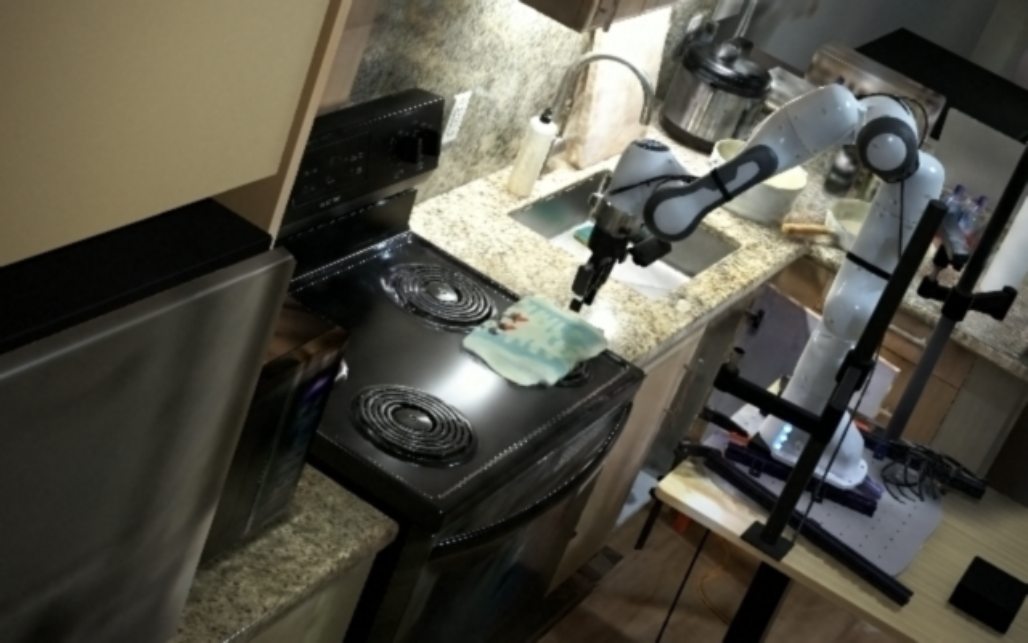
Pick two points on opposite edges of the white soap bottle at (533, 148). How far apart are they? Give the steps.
Real size ≈ 17.7 cm
Endpoints: (516, 194), (543, 123)
Size in the image = sqrt((543 - 516)^2 + (194 - 123)^2) = 76 px
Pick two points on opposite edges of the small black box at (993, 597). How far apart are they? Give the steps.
Real size ≈ 11.4 cm
Endpoints: (960, 578), (1018, 611)
Size in the image = sqrt((1018 - 960)^2 + (611 - 578)^2) = 67 px
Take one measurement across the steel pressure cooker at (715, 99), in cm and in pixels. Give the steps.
Real size ≈ 31.2 cm
Endpoints: (695, 149), (740, 37)
Size in the image = sqrt((740 - 695)^2 + (149 - 37)^2) = 121 px
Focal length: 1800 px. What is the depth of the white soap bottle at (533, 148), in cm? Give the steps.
Depth = focal length * real size / size in the image = 1800 * 17.7 / 76 = 419.2 cm
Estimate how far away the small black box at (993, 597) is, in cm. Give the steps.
Depth = focal length * real size / size in the image = 1800 * 11.4 / 67 = 306.3 cm
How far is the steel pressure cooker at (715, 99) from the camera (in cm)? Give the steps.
Depth = focal length * real size / size in the image = 1800 * 31.2 / 121 = 464.1 cm
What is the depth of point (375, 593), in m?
2.898
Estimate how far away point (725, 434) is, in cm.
353.5
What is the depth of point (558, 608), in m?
4.210
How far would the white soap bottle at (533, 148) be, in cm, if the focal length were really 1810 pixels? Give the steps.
Depth = focal length * real size / size in the image = 1810 * 17.7 / 76 = 421.5 cm
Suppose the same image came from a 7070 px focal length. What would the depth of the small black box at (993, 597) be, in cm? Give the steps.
Depth = focal length * real size / size in the image = 7070 * 11.4 / 67 = 1203.0 cm
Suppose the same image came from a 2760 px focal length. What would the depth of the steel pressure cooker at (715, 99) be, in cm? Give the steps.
Depth = focal length * real size / size in the image = 2760 * 31.2 / 121 = 711.7 cm
